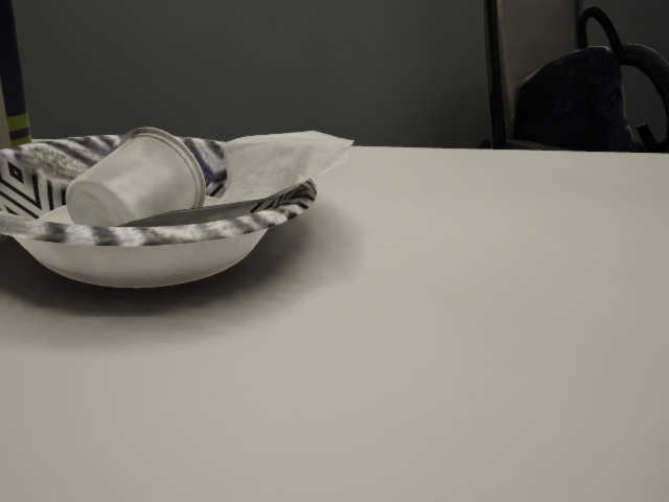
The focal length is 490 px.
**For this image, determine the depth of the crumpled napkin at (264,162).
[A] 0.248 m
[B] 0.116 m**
[A]

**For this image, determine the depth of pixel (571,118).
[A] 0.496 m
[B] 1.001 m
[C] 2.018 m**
[B]

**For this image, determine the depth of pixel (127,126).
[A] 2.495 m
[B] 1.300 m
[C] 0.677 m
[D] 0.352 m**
[B]

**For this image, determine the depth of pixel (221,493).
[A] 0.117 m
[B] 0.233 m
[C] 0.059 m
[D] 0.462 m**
[A]

